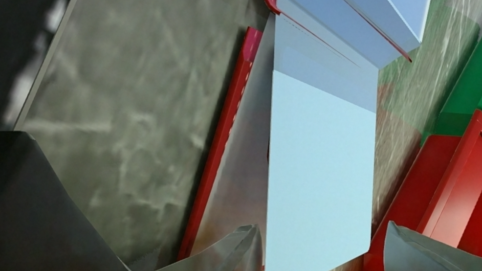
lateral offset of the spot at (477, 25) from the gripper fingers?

right: 0.123 metres

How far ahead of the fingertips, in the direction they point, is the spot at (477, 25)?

0.281 metres

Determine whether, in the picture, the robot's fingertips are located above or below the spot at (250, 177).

below

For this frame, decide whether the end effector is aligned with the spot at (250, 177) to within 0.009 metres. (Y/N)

N

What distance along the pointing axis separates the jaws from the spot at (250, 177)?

0.017 metres

